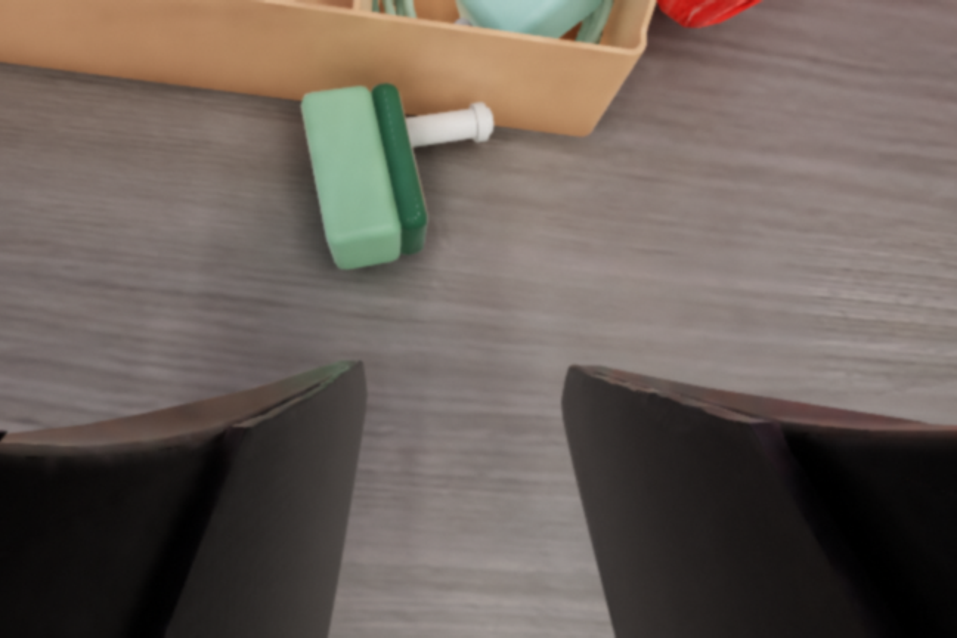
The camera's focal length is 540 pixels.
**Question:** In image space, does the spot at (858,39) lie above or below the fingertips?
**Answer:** above

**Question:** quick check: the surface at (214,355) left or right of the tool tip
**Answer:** left

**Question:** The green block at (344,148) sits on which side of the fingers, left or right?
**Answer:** left

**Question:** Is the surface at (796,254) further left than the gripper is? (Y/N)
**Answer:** N

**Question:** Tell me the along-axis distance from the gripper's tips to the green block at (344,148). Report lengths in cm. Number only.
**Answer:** 7.3

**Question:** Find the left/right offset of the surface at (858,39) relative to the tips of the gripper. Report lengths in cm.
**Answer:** 15.8 right

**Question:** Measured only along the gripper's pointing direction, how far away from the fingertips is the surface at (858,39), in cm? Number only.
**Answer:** 16.4

